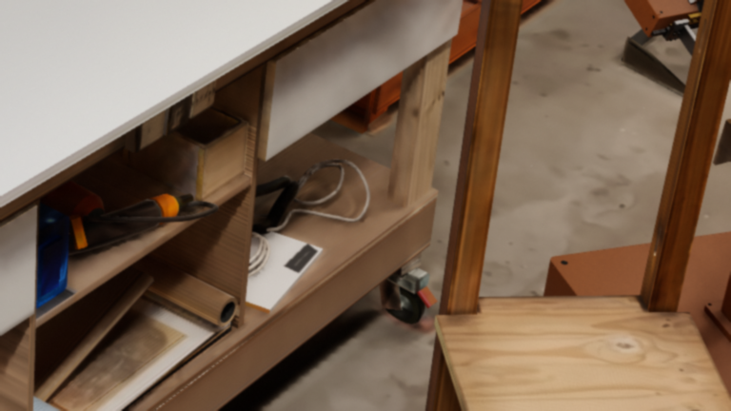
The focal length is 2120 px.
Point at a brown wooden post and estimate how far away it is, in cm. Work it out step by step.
Pixel: (677, 224)
Edge pixels: (671, 151), (711, 160)
Apparent size = sqrt((711 - 671)**2 + (160 - 151)**2) = 41 px
True size ~ 6.0 cm
Depth = focal length * true size / apparent size = 2120 * 6.0 / 41 = 310.2 cm
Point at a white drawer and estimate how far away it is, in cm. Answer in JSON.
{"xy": [310, 72], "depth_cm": 315.4}
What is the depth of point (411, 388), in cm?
366.5
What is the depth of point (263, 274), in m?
3.438
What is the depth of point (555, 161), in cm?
434.2
